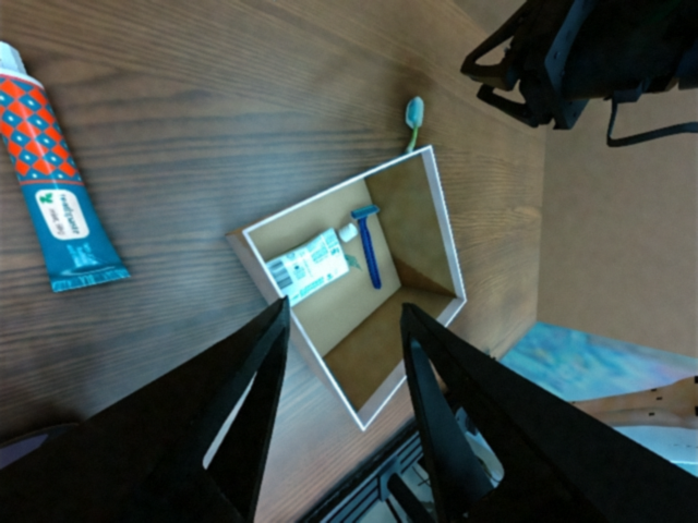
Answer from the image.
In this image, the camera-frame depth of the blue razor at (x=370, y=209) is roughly 27 centimetres.
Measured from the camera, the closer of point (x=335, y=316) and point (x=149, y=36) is point (x=149, y=36).
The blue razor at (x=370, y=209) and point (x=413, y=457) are 43 centimetres apart.
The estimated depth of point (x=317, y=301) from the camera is 26 centimetres.
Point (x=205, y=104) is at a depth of 18 centimetres.
